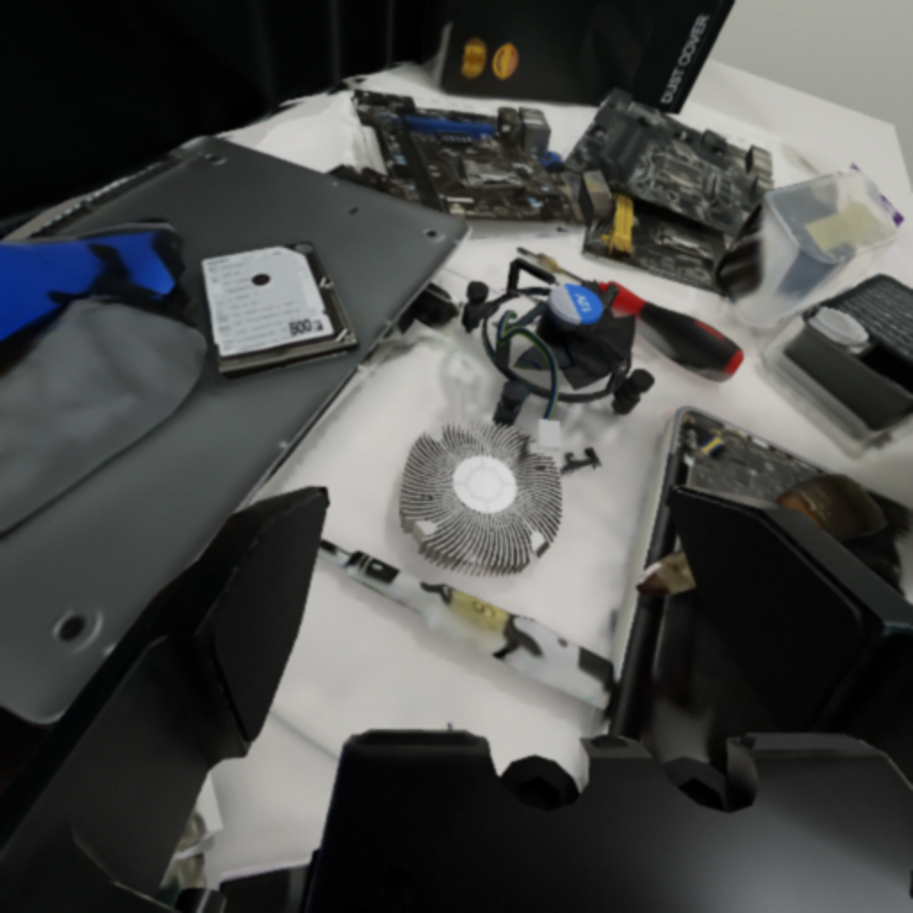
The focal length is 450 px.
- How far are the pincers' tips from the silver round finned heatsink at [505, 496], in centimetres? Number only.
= 11.8
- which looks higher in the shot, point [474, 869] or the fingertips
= the fingertips
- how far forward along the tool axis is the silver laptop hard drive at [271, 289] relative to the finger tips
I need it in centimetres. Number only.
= 16.7
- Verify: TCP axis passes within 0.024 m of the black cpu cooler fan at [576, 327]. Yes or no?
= no
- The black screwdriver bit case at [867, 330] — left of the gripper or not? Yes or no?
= no
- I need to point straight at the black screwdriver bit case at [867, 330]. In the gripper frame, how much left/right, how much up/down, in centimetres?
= right by 29.0, down by 1.4
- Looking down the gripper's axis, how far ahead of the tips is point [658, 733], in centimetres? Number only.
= 1.7
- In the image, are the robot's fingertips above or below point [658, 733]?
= above
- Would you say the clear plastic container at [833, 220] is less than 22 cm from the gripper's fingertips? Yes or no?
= no
